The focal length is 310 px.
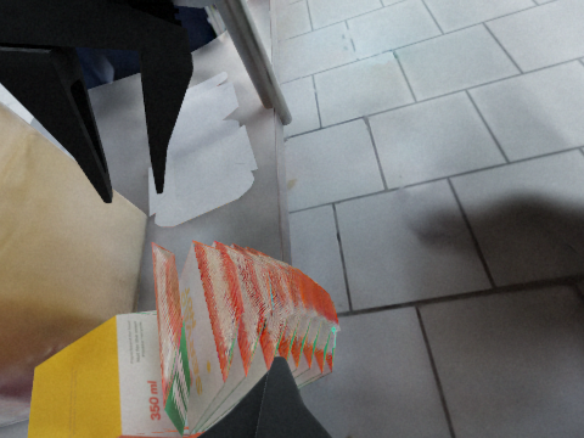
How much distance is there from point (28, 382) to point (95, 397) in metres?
0.144

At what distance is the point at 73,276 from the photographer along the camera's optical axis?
12.56 inches

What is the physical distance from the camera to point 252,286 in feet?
0.667

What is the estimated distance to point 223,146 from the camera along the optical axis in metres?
0.487

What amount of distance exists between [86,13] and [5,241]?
25.1 centimetres

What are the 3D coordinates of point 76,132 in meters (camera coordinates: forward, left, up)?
(0.133, 0.092, 0.037)

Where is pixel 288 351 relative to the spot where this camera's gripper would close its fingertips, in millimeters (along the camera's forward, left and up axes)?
(123, -1, -45)

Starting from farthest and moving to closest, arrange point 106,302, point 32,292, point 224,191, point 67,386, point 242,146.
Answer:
point 242,146 > point 224,191 > point 106,302 > point 32,292 > point 67,386

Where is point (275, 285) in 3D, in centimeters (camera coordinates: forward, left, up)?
(22.3, 1.3, -4.8)

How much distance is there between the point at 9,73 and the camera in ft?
0.361

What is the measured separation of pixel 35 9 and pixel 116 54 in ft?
2.188

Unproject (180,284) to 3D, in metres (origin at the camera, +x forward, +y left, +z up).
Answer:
(0.256, 0.093, -0.054)

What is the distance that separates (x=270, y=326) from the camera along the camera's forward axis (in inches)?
8.26

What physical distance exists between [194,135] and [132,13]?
421 millimetres

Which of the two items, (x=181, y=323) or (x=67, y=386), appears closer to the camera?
(x=181, y=323)

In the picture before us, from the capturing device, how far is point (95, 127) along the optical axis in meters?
0.167

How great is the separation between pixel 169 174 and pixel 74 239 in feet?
0.609

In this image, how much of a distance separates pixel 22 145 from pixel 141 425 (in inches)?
11.29

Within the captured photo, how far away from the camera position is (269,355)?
0.658 feet

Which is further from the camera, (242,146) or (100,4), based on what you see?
(242,146)

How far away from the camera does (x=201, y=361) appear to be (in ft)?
0.668

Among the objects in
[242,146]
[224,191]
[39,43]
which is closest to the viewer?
[39,43]

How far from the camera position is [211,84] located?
589mm

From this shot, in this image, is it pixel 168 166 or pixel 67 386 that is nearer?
pixel 67 386

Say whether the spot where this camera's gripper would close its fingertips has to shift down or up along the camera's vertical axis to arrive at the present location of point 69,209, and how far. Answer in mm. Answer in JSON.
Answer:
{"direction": "up", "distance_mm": 57}

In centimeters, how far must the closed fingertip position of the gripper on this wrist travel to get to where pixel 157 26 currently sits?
13.8

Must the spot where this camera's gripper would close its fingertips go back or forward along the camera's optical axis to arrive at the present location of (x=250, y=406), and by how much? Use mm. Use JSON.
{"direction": "back", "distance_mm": 30}
